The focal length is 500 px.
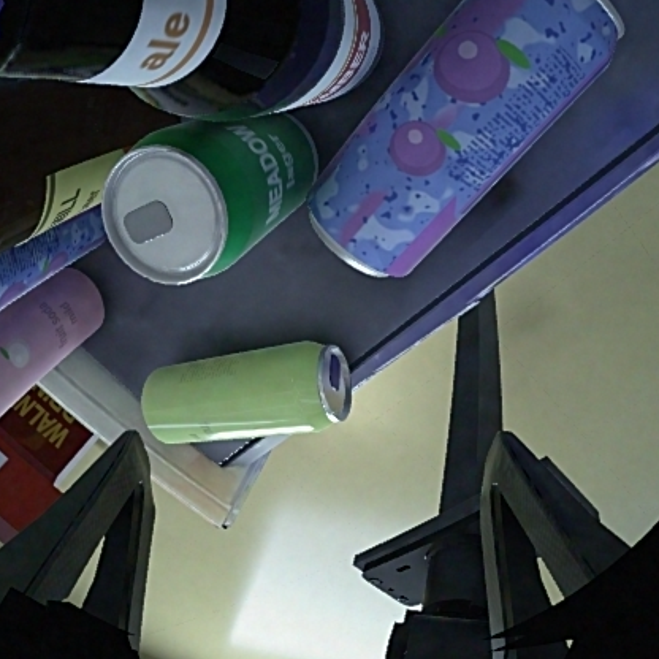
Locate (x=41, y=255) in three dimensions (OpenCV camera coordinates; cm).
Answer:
(-16.4, -4.5, 25.1)

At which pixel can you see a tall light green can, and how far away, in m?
(298, 403), 0.286 m

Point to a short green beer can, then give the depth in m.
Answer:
(217, 186), 0.170 m

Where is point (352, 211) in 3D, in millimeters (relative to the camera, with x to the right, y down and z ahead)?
(10, -52, 215)

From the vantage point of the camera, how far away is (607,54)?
6.40 inches

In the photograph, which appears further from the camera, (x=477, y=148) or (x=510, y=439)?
(x=477, y=148)

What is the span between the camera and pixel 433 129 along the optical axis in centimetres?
18.8

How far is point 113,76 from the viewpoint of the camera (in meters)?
0.09

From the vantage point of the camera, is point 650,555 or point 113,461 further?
point 113,461

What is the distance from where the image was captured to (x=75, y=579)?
71 millimetres

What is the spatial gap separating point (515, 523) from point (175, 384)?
0.870ft

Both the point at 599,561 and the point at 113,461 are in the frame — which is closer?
the point at 599,561

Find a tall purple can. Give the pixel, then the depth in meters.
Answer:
(540,34), 0.157 meters

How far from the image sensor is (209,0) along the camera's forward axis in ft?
0.31

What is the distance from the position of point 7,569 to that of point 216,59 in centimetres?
11.9

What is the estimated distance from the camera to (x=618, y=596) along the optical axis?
0.01 meters

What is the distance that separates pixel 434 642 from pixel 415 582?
0.469 ft

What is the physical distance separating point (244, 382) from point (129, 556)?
0.20m

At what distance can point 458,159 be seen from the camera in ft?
0.63

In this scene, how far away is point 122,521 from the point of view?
0.10m
